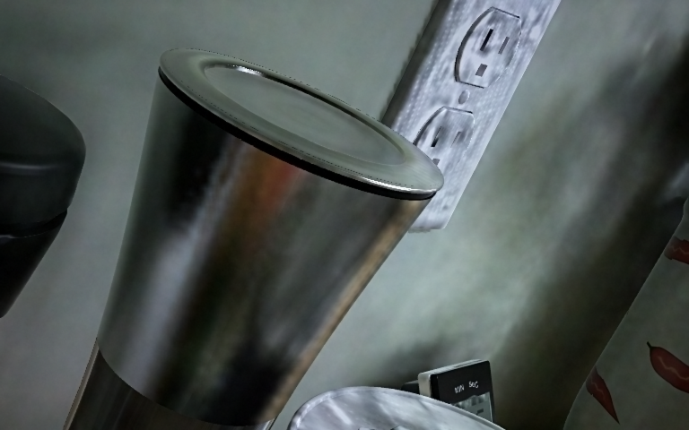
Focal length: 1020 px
The distance from the camera to pixel [112, 33] is 25.5 cm.
The estimated depth of pixel [401, 339] from the camera is 45.1 cm.
Looking through the camera, pixel [633, 90] is about 48.2 cm away.
Pixel [518, 198] lies at a distance from pixel [44, 116] of about 30.4 cm.
Along the camera's viewing axis, pixel [628, 349] is 57.5 cm out.
From the lens, pixel [518, 198] is about 45.7 cm away.
The camera sees pixel [44, 116] at a depth of 18.4 cm.
The distance from the camera to pixel [187, 35] is 27.2 cm.
